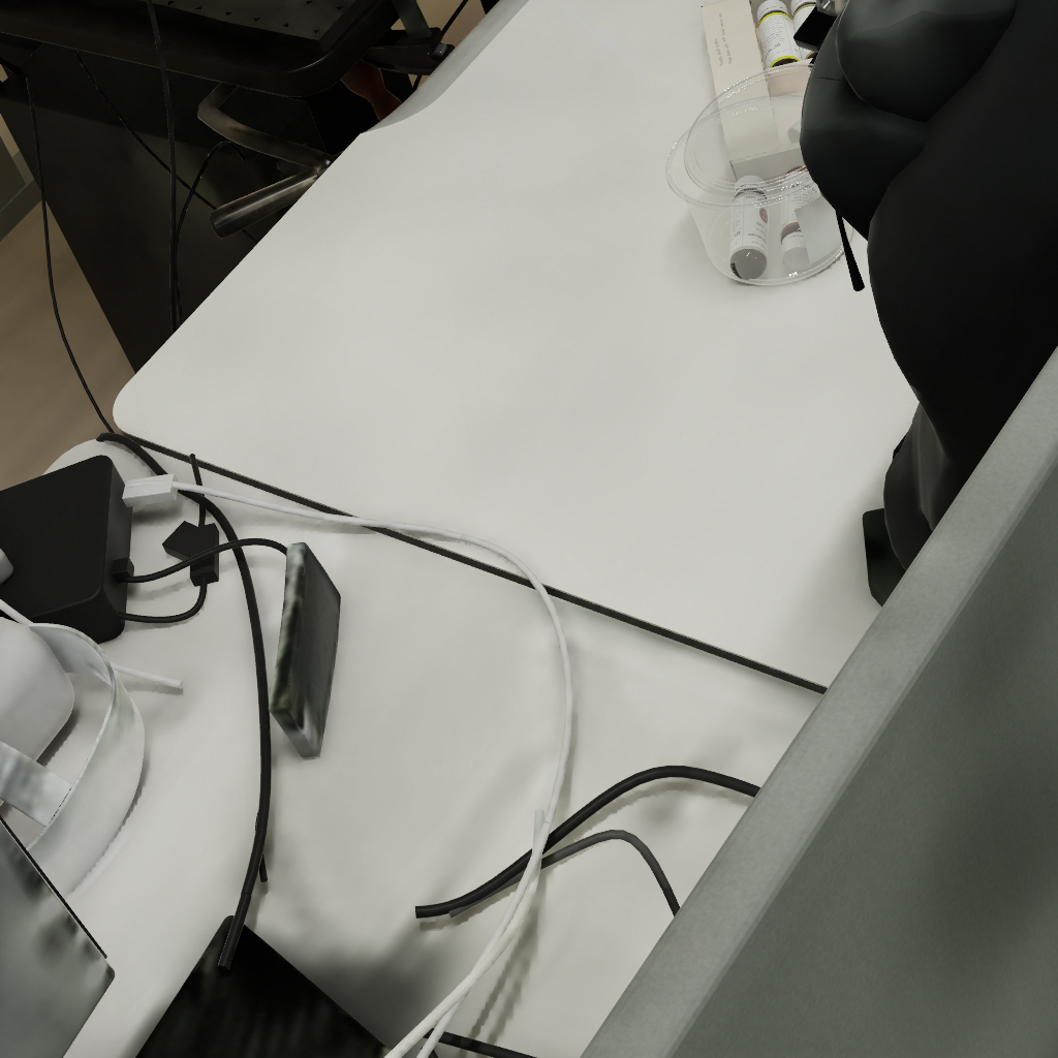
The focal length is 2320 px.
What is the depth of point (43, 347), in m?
2.804
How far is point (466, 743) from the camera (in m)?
1.284
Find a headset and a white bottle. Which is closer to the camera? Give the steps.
Headset: pixel (26, 670), depth ≈ 131.3 cm
White bottle: pixel (772, 25), depth ≈ 160.8 cm
Depths: 131.3 < 160.8
Closer: headset
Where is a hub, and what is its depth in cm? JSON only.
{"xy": [305, 579], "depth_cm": 133.2}
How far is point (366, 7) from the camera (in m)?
1.759
